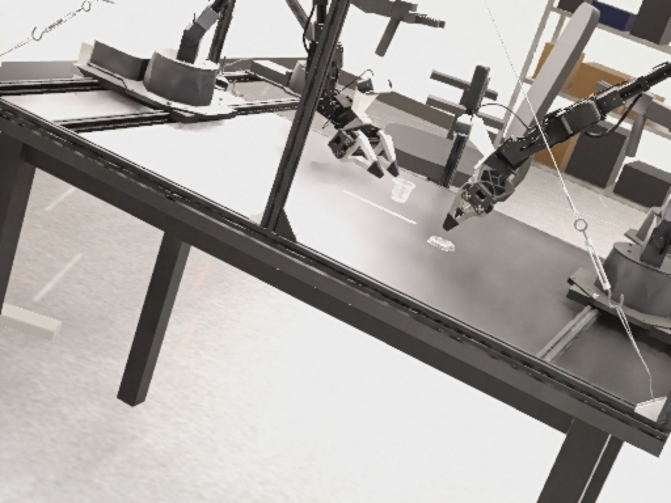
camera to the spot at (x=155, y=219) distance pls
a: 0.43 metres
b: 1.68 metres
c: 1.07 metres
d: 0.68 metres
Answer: b
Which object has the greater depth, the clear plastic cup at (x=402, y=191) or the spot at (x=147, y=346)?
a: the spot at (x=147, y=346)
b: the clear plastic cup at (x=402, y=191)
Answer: a
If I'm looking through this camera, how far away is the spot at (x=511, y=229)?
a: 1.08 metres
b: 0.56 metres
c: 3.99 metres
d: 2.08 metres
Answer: d
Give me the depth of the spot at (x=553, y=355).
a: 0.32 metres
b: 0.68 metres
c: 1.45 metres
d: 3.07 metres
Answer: c
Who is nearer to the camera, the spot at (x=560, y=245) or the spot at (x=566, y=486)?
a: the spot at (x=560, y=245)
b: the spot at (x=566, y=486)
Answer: b
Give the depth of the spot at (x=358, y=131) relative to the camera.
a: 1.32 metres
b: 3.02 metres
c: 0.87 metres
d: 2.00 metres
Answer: d
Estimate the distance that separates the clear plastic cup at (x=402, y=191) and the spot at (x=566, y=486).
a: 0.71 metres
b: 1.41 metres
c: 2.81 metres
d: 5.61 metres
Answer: a
